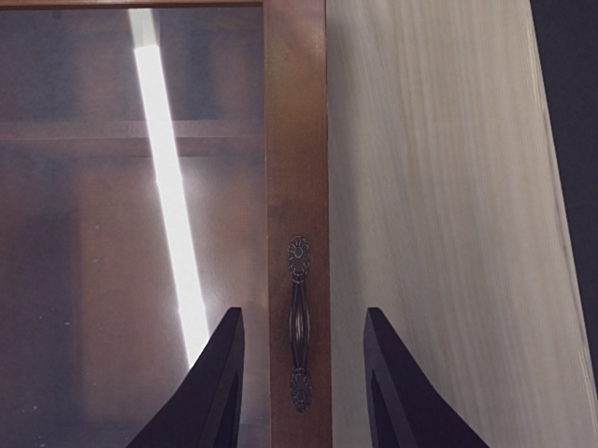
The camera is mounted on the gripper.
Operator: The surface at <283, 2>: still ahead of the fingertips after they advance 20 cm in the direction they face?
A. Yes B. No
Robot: B
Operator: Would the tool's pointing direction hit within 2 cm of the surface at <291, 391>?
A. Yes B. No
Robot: B
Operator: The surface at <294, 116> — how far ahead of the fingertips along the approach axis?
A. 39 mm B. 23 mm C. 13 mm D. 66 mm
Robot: D
